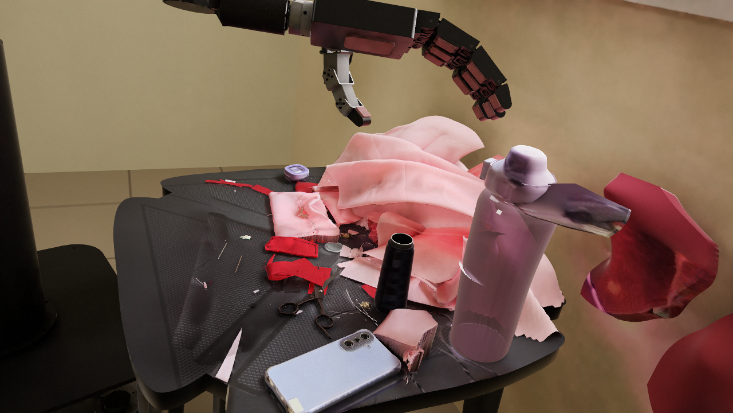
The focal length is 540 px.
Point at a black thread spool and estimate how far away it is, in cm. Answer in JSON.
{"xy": [390, 276], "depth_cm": 79.8}
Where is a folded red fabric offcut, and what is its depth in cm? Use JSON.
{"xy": [285, 271], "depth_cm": 86.0}
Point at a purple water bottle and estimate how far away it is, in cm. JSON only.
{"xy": [488, 296], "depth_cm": 72.2}
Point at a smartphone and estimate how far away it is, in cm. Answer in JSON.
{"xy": [320, 370], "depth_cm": 69.5}
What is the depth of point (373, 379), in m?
0.695
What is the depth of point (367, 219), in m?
1.079
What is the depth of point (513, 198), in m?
0.672
